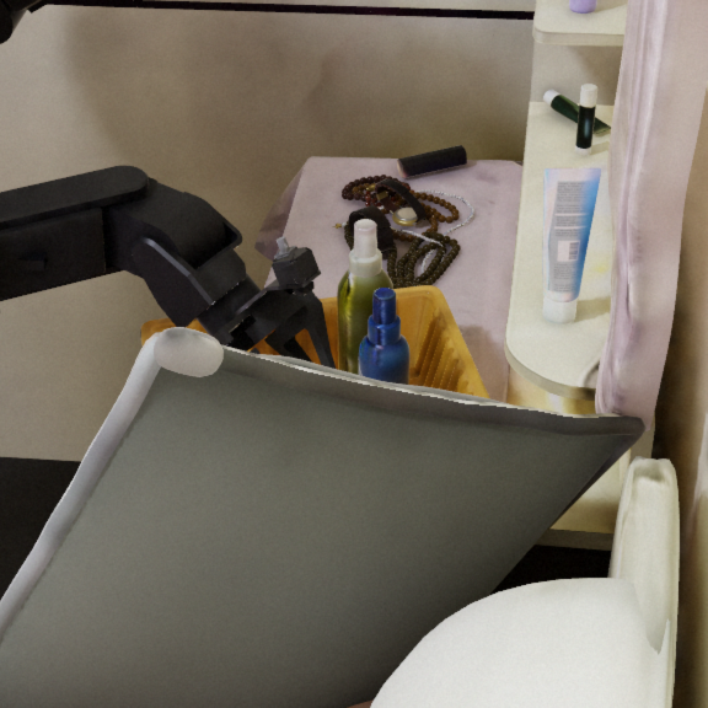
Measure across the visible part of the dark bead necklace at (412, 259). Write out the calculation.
Actual size ≈ 7.1 cm
Opposite edges: (387, 263), (457, 254)
Size in pixels = √((457 - 387)² + (263 - 254)²) = 71 px
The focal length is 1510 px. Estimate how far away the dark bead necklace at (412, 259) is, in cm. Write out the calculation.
Distance from the camera = focal length × actual size / size in pixels = 1510 × 7.1 / 71 = 151.0 cm
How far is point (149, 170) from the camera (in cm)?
197.8
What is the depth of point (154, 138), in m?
1.948
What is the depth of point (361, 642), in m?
1.114
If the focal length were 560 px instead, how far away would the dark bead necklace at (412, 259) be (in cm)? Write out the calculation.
Distance from the camera = focal length × actual size / size in pixels = 560 × 7.1 / 71 = 56.0 cm
